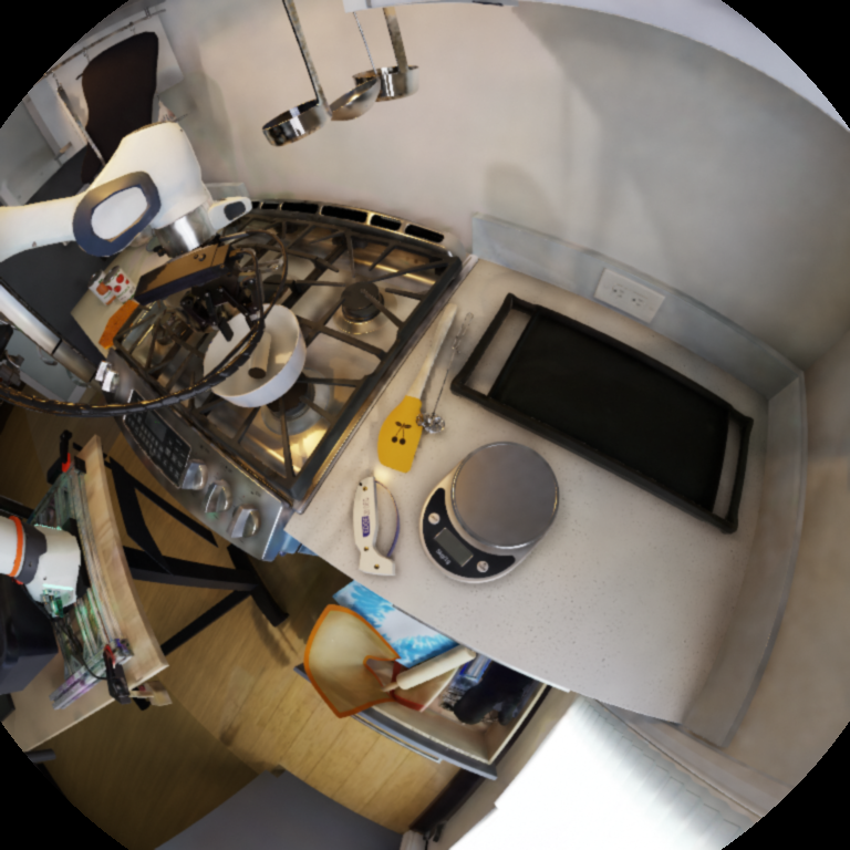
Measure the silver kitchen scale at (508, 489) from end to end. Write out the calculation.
Real size ≈ 20.2 cm
Edge pixels: (434, 566), (543, 458)
Size in the image = √((543 − 434)² + (566 − 458)²) = 153 px
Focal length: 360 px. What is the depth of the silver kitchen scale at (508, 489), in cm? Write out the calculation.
Depth = focal length × real size ÷ size in the image = 360 × 20.2 ÷ 153 = 47.5 cm
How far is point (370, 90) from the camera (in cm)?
23.0
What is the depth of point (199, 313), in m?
0.464
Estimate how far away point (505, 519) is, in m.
0.433
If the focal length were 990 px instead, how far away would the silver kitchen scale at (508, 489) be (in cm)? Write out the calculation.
Depth = focal length × real size ÷ size in the image = 990 × 20.2 ÷ 153 = 130.7 cm
